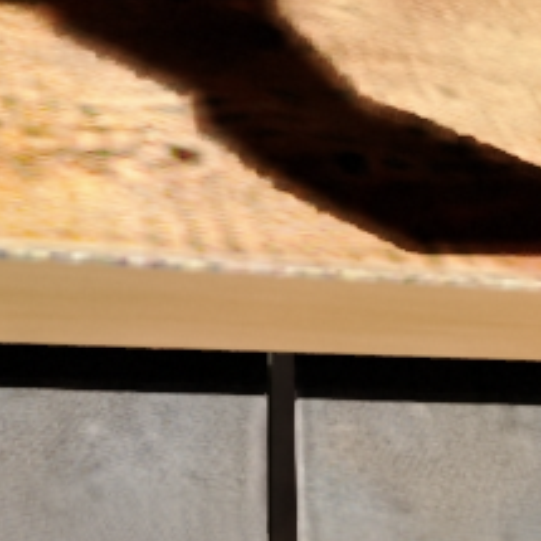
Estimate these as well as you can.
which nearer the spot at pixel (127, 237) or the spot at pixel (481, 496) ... spot at pixel (127, 237)
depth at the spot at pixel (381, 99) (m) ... 0.26
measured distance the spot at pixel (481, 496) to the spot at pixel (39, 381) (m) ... 0.08
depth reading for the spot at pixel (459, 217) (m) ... 0.24
